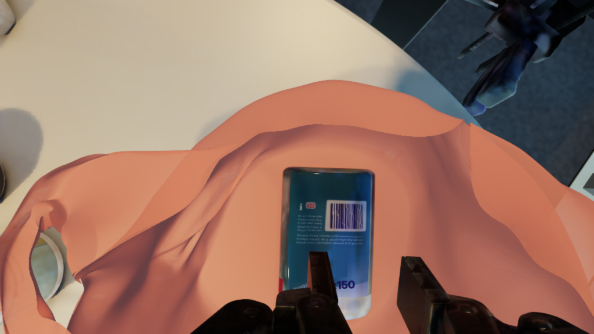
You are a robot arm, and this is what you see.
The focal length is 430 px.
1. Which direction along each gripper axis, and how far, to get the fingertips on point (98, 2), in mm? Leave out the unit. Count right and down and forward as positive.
[-159, -129, 163]
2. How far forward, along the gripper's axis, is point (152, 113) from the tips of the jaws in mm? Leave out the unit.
148
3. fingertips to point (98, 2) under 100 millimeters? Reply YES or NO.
NO
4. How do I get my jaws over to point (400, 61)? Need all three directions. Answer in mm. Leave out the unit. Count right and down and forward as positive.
[52, -89, 156]
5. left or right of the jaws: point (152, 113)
left
